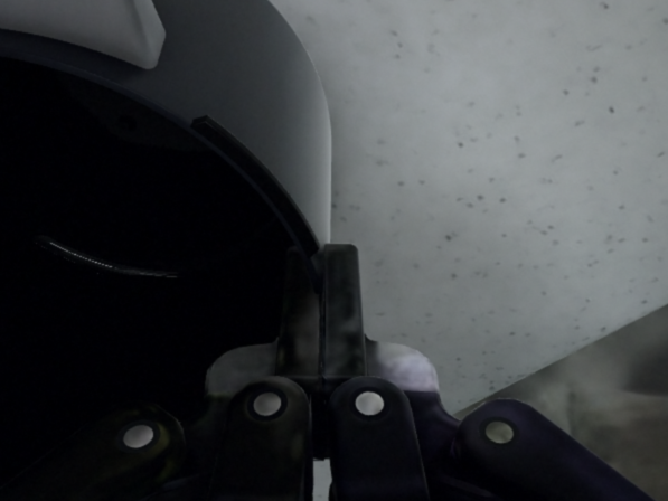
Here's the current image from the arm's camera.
Input: At what distance from the camera does the point at (229,472) appear? (in m)
Output: 0.110
Input: what is distance of the point at (319,5) to the camera
(in m)
Output: 0.227
Input: quick check: the point at (8,223) or the point at (570,329) closer to cam?
Output: point at (8,223)
Input: Measure the straight-line distance from the point at (591,192) to the point at (281,427). (in m)
Output: 0.174
Input: The point at (281,427) is how far from the camera? (in m)
Output: 0.117
Input: Can you tell how far the point at (591,192) is from the camera? (in m)
Output: 0.259
Input: Along the viewing direction, how far away is the point at (492,186)? (in m)
Output: 0.260
Input: How far apart are the point at (492,186) and the point at (319,5) in real space, point to point? (in m)
Output: 0.080
